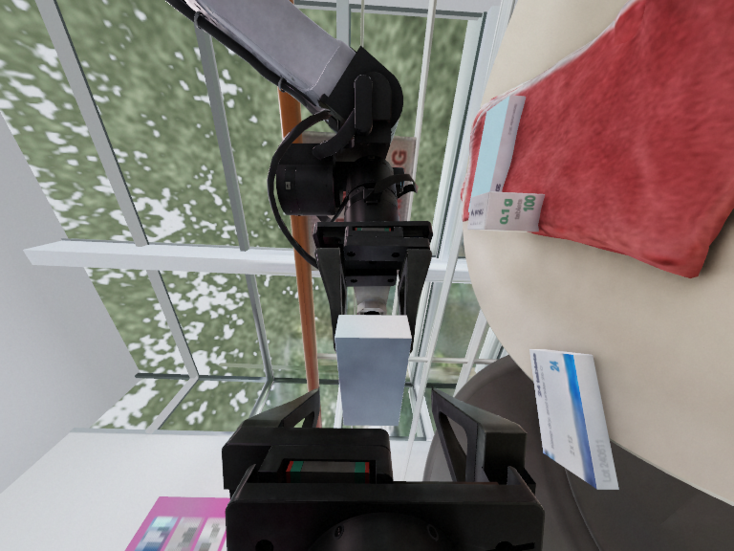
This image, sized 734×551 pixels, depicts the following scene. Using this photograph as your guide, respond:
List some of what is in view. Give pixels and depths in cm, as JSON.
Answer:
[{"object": "small white box", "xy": [502, 214], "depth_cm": 25.5}]

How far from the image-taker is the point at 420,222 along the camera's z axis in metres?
0.19

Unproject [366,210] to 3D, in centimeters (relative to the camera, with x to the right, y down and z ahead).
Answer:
(0.0, -5.8, 20.0)

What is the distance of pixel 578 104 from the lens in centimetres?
22.0

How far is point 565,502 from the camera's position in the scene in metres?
0.54

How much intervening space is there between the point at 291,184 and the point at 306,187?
0.048 feet

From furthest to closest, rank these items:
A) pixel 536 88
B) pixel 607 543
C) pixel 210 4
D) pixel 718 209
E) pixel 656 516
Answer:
pixel 607 543, pixel 656 516, pixel 536 88, pixel 210 4, pixel 718 209

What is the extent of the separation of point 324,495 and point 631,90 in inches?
13.00

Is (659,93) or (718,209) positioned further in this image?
(659,93)

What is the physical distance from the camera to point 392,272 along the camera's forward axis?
0.21m

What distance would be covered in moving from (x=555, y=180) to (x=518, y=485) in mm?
283

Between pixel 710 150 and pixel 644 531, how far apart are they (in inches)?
25.59

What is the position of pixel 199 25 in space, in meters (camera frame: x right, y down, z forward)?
(-0.167, -0.249, 0.222)

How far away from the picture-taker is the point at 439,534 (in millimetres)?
68

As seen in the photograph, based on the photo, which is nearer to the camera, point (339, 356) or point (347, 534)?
point (347, 534)

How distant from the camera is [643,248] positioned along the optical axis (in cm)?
15.8

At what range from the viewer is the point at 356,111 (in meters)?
0.20

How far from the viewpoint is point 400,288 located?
7.86 inches
